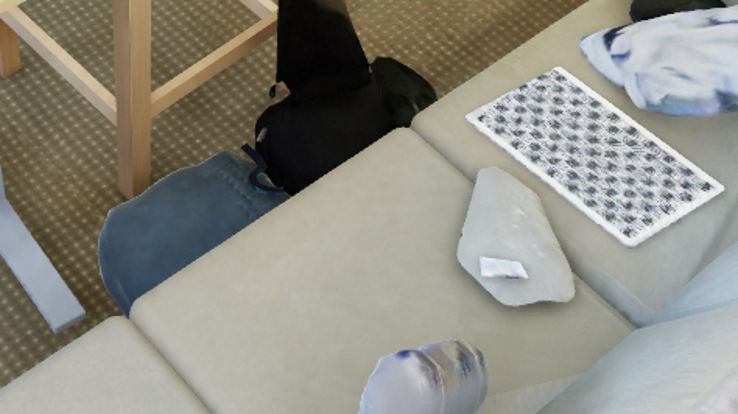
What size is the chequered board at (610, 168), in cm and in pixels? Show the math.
Actual span: about 33.7 cm
Opposite edges: (509, 92), (678, 219)
Span in pixels = sqrt((678 - 509)^2 + (219 - 92)^2) = 211 px
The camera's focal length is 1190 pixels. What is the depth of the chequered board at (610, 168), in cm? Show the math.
Depth = focal length * actual span / span in pixels = 1190 * 33.7 / 211 = 190.1 cm
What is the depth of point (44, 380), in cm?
162.7
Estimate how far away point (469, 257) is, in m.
1.751
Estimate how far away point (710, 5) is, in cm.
205.9
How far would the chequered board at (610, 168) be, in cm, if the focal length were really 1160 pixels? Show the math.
Depth = focal length * actual span / span in pixels = 1160 * 33.7 / 211 = 185.3 cm
